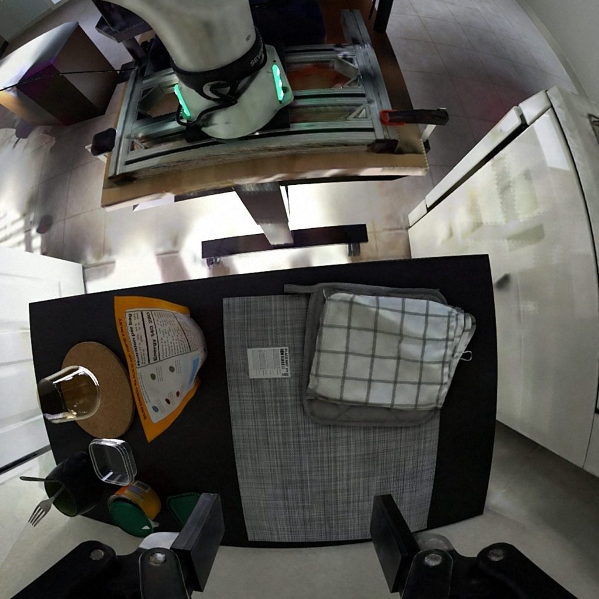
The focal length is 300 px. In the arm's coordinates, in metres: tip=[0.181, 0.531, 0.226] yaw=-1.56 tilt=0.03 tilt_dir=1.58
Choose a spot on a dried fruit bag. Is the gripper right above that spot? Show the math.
Dried fruit bag: at (165, 375)
Where the gripper would land: (305, 369)
Error right in the picture: about -0.155 m
Error up in the picture: about 0.011 m, ignoring height (the point only appears below the landing spot because of the viewpoint)
Picture right, in the arm's axes = (cos(yaw), sin(yaw)) = (cos(-1.56), sin(-1.56)) = (0.011, -1.000)
Picture up, in the arm's axes = (-sin(yaw), cos(yaw)) = (1.000, 0.011)
Move = error right * picture right + error up * picture up = -0.155 * (0.011, -1.000) + 0.011 * (1.000, 0.011) = (0.009, 0.155) m
Target = tip + move = (0.181, 0.531) + (0.009, 0.155) = (0.190, 0.686) m
Length of the move = sqrt(0.009^2 + 0.155^2) = 0.155 m
Lined up (within 0.02 m)? 0.155 >= 0.02, so no
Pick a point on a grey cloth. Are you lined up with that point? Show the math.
Grey cloth: at (370, 414)
Where the gripper would land: (305, 369)
Error right in the picture: about 0.096 m
Error up in the picture: about -0.069 m
Picture right, in the arm's axes = (cos(yaw), sin(yaw)) = (cos(-1.56), sin(-1.56)) = (0.011, -1.000)
Picture up, in the arm's axes = (-sin(yaw), cos(yaw)) = (1.000, 0.011)
Move = error right * picture right + error up * picture up = 0.096 * (0.011, -1.000) + (-0.069) * (1.000, 0.011) = (-0.068, -0.097) m
Target = tip + move = (0.181, 0.531) + (-0.068, -0.097) = (0.113, 0.434) m
Length of the move = sqrt((-0.068)^2 + (-0.097)^2) = 0.118 m
Lined up (within 0.02 m)? 0.118 >= 0.02, so no
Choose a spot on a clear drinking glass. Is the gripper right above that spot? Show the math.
Clear drinking glass: at (83, 391)
Where the gripper would land: (305, 369)
Error right in the picture: about -0.344 m
Error up in the picture: about -0.044 m
Picture right, in the arm's axes = (cos(yaw), sin(yaw)) = (cos(-1.56), sin(-1.56)) = (0.011, -1.000)
Picture up, in the arm's axes = (-sin(yaw), cos(yaw)) = (1.000, 0.011)
Move = error right * picture right + error up * picture up = -0.344 * (0.011, -1.000) + (-0.044) * (1.000, 0.011) = (-0.048, 0.344) m
Target = tip + move = (0.181, 0.531) + (-0.048, 0.344) = (0.133, 0.875) m
Length of the move = sqrt((-0.048)^2 + 0.344^2) = 0.347 m
Lined up (within 0.02 m)? 0.347 >= 0.02, so no
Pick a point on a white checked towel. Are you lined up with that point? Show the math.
White checked towel: at (382, 357)
Where the gripper would land: (305, 369)
Error right in the picture: about 0.109 m
Error up in the picture: about 0.018 m
Picture right, in the arm's axes = (cos(yaw), sin(yaw)) = (cos(-1.56), sin(-1.56)) = (0.011, -1.000)
Picture up, in the arm's axes = (-sin(yaw), cos(yaw)) = (1.000, 0.011)
Move = error right * picture right + error up * picture up = 0.109 * (0.011, -1.000) + 0.018 * (1.000, 0.011) = (0.019, -0.109) m
Target = tip + move = (0.181, 0.531) + (0.019, -0.109) = (0.200, 0.422) m
Length of the move = sqrt(0.019^2 + (-0.109)^2) = 0.111 m
Lined up (within 0.02 m)? 0.111 >= 0.02, so no
